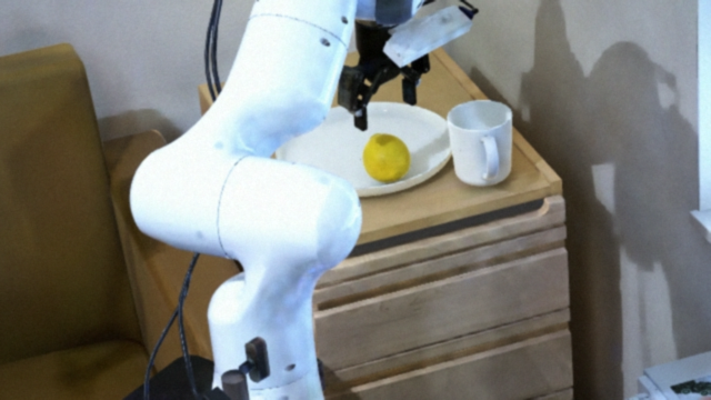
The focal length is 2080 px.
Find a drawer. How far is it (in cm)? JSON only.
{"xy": [467, 290], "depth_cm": 295.3}
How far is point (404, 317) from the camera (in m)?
2.94
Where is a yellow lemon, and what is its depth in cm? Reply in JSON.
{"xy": [392, 157], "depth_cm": 293.3}
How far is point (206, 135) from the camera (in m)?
2.14
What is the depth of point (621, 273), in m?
3.10
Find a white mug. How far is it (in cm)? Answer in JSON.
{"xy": [483, 137], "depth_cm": 289.3}
